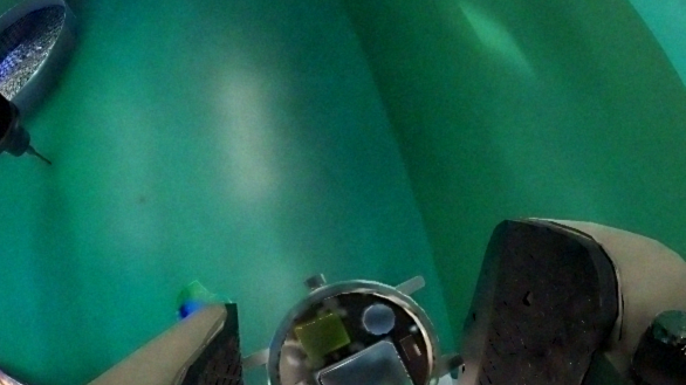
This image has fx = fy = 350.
<question>Would the gripper still be short of the round shallow dish at pixel (31, 14) after advancing 30 cm in the direction it points? (yes/no)</question>
<answer>no</answer>
<question>Which way is the round shallow dish at pixel (31, 14) from the fingertips, left or right, and how far? Report lengths in centimeters.</question>
<answer>left 21.7</answer>
<question>how far ahead along the gripper direction is the long thin strip at pixel (1, 382)
Report lengths in centimeters.</question>
<answer>2.1</answer>
<question>Which vertical adjustment, up or down in the camera picture, aims the jaws straight at the long thin strip at pixel (1, 382)?</question>
<answer>down</answer>
<question>The long thin strip at pixel (1, 382) sits on which side of the fingers, left or right?</question>
<answer>left</answer>
